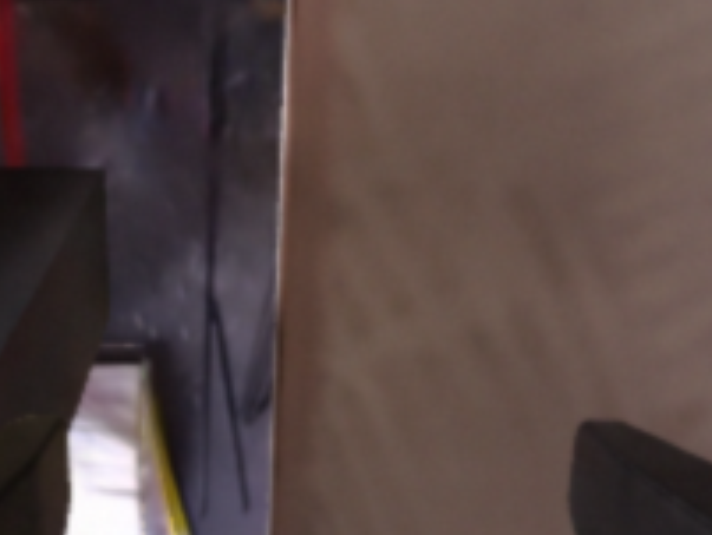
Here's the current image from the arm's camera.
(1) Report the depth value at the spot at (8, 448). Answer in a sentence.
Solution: The spot at (8, 448) sits about 3.7 in away.
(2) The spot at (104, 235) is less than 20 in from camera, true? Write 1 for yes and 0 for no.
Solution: 0
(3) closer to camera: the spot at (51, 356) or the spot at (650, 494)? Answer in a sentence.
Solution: Pretty sure it's the spot at (650, 494).
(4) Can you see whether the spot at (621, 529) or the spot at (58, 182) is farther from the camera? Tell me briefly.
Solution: Probably the spot at (58, 182).
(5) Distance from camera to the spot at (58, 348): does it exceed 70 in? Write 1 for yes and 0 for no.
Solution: 0
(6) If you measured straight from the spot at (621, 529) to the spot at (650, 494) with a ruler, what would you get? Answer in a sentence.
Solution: I get 0.3 in.
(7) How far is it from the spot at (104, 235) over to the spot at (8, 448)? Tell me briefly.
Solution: Straight line: 33.4 in.
